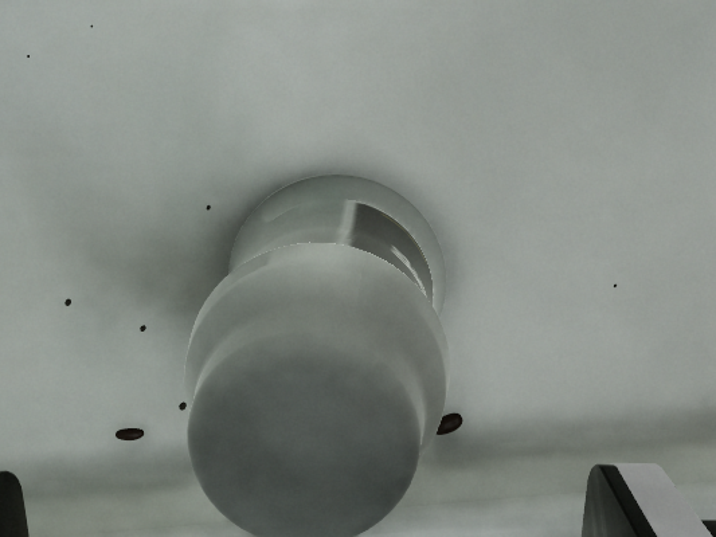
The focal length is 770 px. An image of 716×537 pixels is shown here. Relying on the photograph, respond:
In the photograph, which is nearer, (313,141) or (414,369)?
(414,369)

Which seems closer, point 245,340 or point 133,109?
point 245,340

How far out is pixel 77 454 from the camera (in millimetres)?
172

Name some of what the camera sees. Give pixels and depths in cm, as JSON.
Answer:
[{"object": "grey shaker", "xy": [359, 306], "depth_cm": 9.8}]

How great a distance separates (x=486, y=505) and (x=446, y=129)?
0.241ft

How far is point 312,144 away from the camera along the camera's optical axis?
151 millimetres

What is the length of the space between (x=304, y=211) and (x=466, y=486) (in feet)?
0.212

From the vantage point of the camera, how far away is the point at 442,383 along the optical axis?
0.106 metres

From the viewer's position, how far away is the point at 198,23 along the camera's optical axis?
14.5cm

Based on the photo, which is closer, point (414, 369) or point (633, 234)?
point (414, 369)

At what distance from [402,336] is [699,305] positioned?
87mm

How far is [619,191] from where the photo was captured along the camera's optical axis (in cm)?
15.1

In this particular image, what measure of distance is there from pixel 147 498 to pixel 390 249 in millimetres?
80

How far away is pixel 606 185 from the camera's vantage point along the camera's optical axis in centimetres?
15.1

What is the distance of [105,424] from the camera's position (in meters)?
0.170

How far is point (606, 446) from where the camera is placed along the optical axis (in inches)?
6.33

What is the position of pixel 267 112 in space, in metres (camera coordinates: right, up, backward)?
(-0.017, 0.030, -0.150)

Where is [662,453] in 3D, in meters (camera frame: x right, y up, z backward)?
(0.063, -0.038, -0.157)
